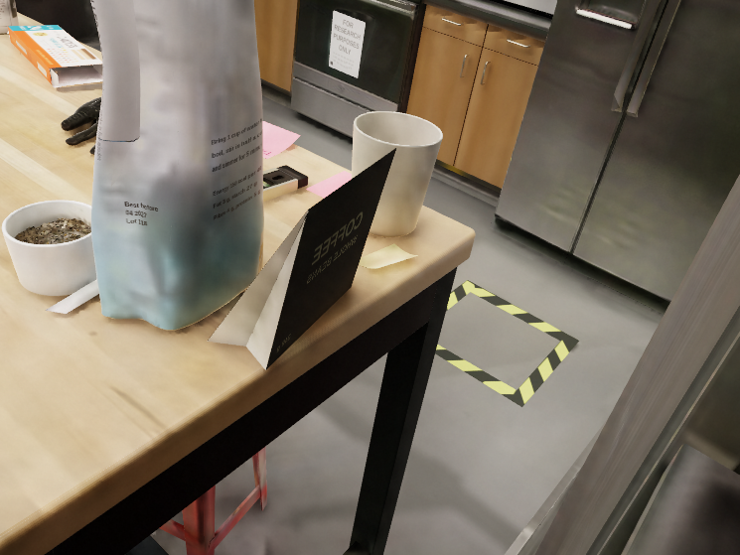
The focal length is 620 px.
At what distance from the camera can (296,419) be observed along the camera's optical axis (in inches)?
24.41

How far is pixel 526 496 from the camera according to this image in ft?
5.583

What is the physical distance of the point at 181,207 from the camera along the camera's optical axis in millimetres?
479

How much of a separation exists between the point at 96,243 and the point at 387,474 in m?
0.629

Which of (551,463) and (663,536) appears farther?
(551,463)

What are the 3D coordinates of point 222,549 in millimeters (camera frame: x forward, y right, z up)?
(1449, -346, -636)

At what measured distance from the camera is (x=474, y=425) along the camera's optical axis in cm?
188.8

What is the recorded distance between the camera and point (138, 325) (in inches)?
21.12

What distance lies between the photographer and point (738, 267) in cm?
39.7

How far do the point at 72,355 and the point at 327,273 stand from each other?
21.6 centimetres

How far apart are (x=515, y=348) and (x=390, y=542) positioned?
923 mm

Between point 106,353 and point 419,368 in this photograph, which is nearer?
point 106,353

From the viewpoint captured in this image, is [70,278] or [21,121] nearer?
[70,278]

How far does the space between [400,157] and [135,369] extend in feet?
1.091

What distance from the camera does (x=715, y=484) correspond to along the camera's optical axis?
12.07 inches

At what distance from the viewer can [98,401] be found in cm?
46.2

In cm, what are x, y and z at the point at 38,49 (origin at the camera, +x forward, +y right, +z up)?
(100.6, -53.8, 37.1)

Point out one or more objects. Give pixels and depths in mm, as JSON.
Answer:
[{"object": "flat white strip", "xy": [83, 296], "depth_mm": 545}, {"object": "black glove", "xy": [93, 112], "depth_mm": 840}, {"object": "white round container", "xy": [67, 266], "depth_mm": 536}]
